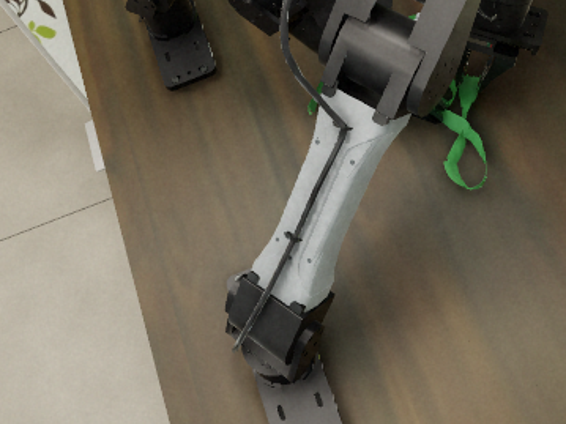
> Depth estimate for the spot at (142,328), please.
I'd say 163.1 centimetres.
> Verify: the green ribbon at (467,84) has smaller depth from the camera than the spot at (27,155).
yep
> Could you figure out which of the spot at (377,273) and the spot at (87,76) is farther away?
The farther one is the spot at (87,76).
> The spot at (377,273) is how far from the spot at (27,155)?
126.4 centimetres
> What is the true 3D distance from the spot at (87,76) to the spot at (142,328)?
Best guess: 77.8 centimetres.
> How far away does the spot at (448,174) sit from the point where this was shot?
Estimated at 83.7 centimetres.
